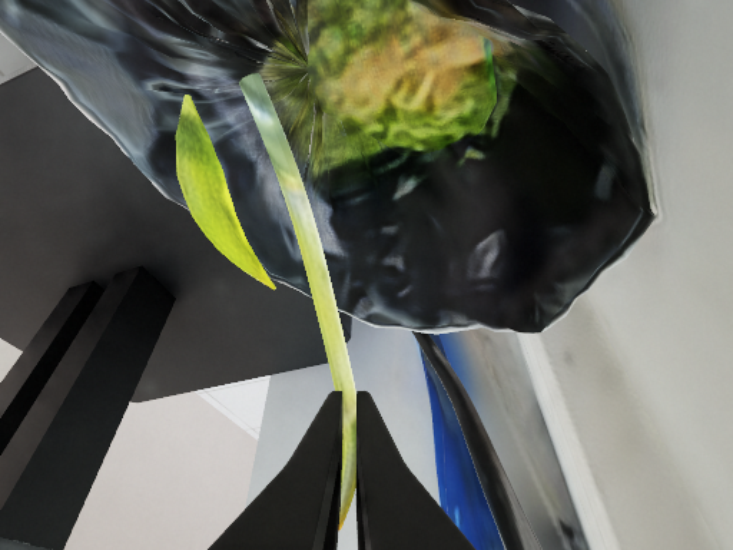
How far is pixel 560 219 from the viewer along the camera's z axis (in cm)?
26.7

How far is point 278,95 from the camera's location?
27.5 cm

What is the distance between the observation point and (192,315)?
69.2 cm

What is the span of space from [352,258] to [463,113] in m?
0.136

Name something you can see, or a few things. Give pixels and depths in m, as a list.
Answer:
- long dark strip [510, 522]: 0.443 m
- loose green stem [324, 295]: 0.099 m

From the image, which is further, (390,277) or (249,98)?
(390,277)

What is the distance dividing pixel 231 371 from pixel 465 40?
74.7cm

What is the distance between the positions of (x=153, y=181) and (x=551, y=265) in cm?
27.5

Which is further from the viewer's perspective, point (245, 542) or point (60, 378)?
point (60, 378)

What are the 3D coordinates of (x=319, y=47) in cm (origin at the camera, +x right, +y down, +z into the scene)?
(-3.1, -15.0, 26.5)

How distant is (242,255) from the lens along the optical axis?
0.101m

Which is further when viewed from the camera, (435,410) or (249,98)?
(435,410)

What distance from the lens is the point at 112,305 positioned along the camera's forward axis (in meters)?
0.557

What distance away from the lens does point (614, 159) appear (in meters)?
0.222

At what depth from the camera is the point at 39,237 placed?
1.867ft

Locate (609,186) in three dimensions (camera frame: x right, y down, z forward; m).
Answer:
(0.145, -0.053, 0.240)

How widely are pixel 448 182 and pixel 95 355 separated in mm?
474

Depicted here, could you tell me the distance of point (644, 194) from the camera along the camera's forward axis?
0.213m
